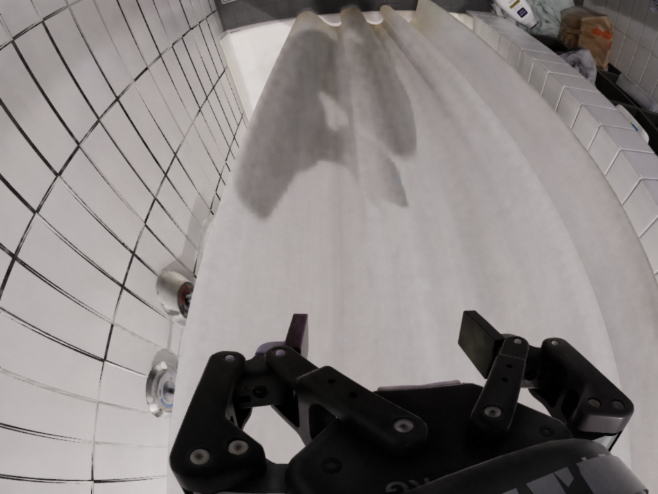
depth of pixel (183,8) Around 62.3 centimetres.
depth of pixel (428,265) Around 27.0 centimetres.
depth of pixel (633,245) Around 24.6 centimetres.
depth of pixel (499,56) Around 48.6 centimetres.
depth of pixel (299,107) Around 49.6 centimetres.
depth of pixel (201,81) Around 78.8 centimetres.
